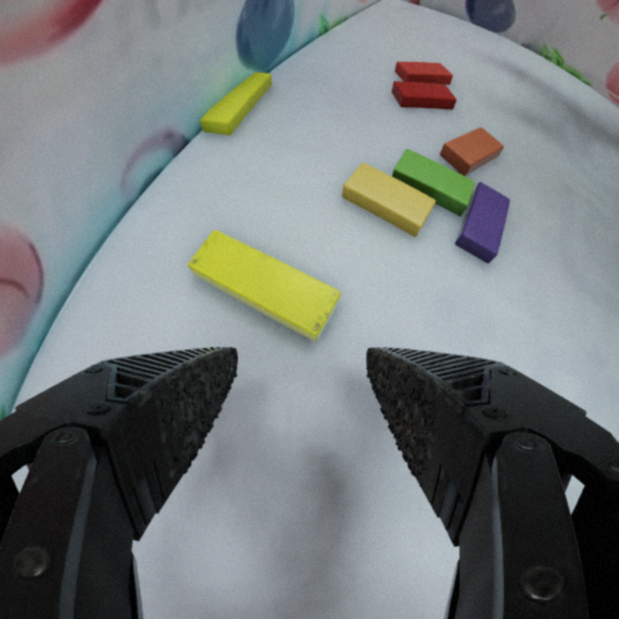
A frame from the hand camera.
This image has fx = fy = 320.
Q1. Find the distance between point <309, 395> and the camera.
1) 3.7 cm
2) 8.1 cm
3) 17.7 cm
A1. 3

Q2. Find the real distance, not the image one, between the dark red short block @ <409, 94> and the long yellow block @ <228, 264>.
1) 13.4 cm
2) 23.8 cm
3) 42.2 cm
A2. 2

Q3. Tell me how far into the scene the purple short block @ <474, 229> sits, measured from the camera.
1) 19.7 cm
2) 35.6 cm
3) 64.1 cm
A3. 1

Q4. How far does the orange short block @ <463, 157> sit from the purple short block @ <474, 229>?
1) 7.3 cm
2) 3.6 cm
A4. 1

Q5. Next: the dark red short block @ <409, 94> or the long yellow block @ <228, 264>, which is closer to the camera?
1) the dark red short block
2) the long yellow block
A5. 2

